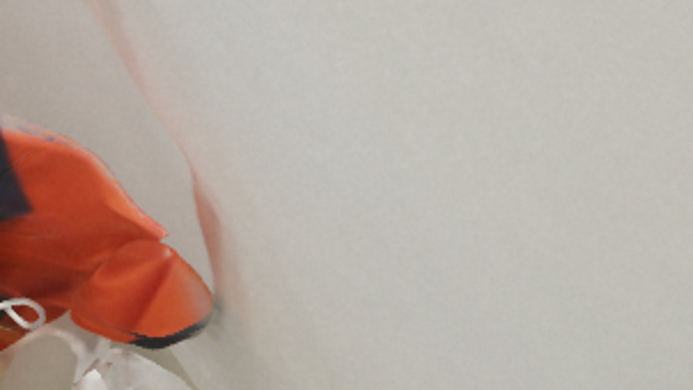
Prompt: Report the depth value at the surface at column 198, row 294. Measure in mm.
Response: 1101 millimetres

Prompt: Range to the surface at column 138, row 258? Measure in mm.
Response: 999 millimetres

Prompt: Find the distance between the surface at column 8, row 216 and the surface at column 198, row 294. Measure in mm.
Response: 140 millimetres

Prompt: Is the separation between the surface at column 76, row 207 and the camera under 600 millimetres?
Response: nope

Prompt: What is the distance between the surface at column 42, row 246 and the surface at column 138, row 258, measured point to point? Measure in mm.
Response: 97 millimetres

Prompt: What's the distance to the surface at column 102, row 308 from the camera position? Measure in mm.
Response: 1092 millimetres

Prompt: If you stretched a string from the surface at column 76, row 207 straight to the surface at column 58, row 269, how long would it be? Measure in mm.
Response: 97 millimetres

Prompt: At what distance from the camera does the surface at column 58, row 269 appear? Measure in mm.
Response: 1103 millimetres

